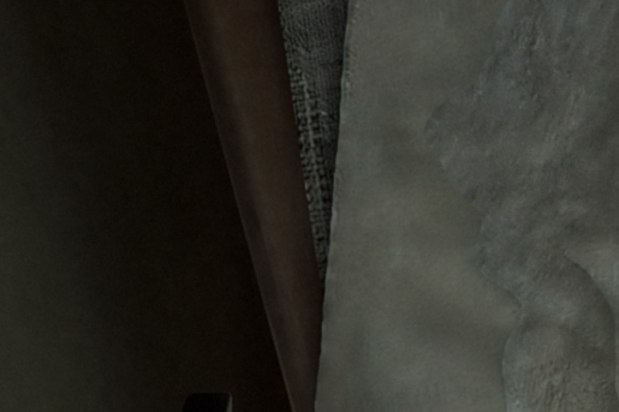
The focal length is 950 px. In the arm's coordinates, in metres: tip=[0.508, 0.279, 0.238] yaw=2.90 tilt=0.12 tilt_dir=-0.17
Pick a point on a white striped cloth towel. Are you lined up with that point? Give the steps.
White striped cloth towel: at (488, 400)
Going straight down, the gripper lands at: (450, 200)
Gap right in the image ≈ 0.017 m
Gap up in the image ≈ -0.076 m
Image right, in the arm's axes = (cos(yaw), sin(yaw)) = (cos(2.90), sin(2.90)) = (-0.971, 0.239)
Image up, in the arm's axes = (-sin(yaw), cos(yaw)) = (-0.239, -0.971)
Move = gap right · image right + gap up · image up = 0.017 · (-0.971, 0.239) + (-0.076) · (-0.239, -0.971) = (0.002, 0.078) m
Target = tip + move = (0.508, 0.279) + (0.002, 0.078) = (0.510, 0.357) m
Distance to move = √(0.002² + 0.078²) = 0.078 m
Lined up (within 0.02 m)? 0.078 ≥ 0.02, so no
